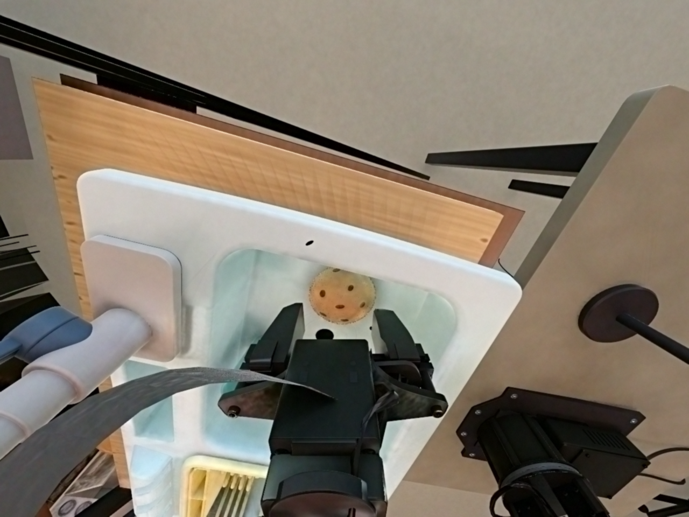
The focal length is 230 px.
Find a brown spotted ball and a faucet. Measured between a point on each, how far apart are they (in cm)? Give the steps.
Brown spotted ball: at (347, 301), depth: about 17.5 cm
Faucet: at (131, 269), depth: about 13.2 cm
Gap across the image: about 12.6 cm
Depth gap = 17.5 - 13.2 = 4.3 cm
Total distance = sqrt(gap across the image^2 + depth gap^2) = sqrt(12.6^2 + 4.3^2) = 13.3 cm
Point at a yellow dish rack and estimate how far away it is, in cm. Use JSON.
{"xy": [209, 473], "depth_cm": 21.3}
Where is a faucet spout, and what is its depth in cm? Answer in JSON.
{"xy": [62, 361], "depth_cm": 10.9}
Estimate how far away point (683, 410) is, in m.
0.332
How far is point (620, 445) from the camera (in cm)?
31.3
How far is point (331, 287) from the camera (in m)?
0.175
